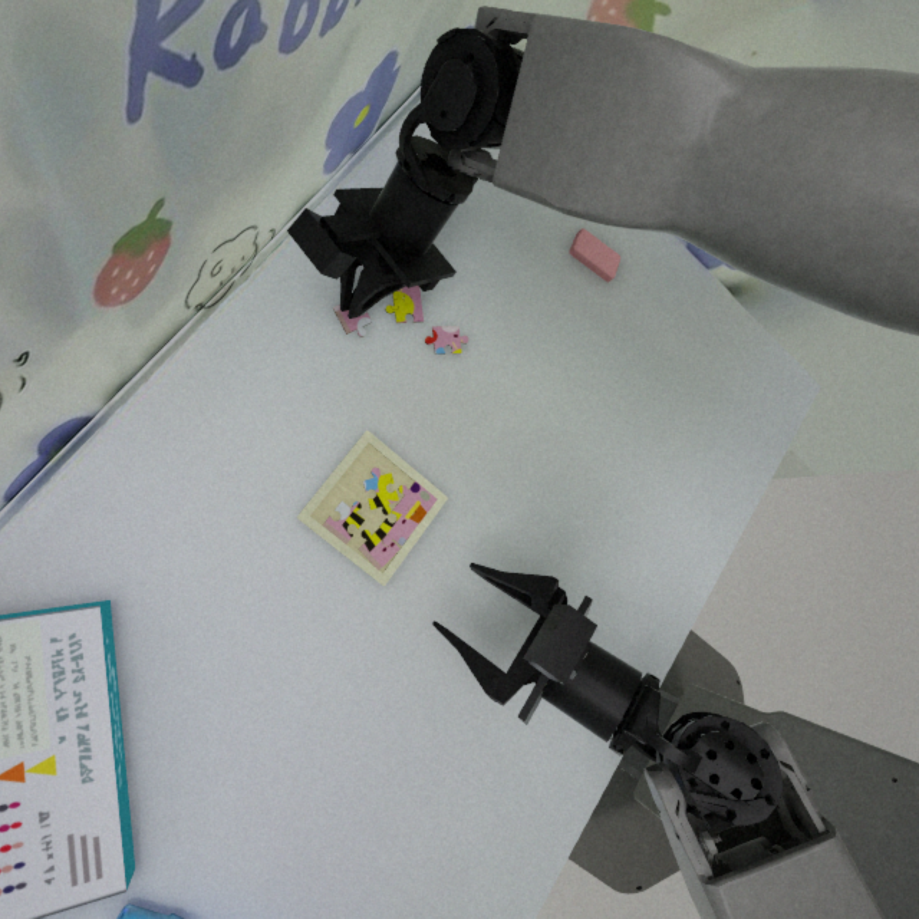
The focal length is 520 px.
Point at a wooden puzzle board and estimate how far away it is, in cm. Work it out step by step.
Location: (346, 481)
Endpoints: (340, 551), (409, 465)
Apparent size = √((409 - 340)² + (551 - 465)²) = 110 px
Real size ≈ 10.7 cm
Distance = focal length · real size / apparent size = 520 · 10.7 / 110 = 50.6 cm
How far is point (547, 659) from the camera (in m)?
0.322
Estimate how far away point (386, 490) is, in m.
0.517
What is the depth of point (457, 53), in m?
0.334
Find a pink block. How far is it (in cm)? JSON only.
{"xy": [598, 254], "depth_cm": 60.2}
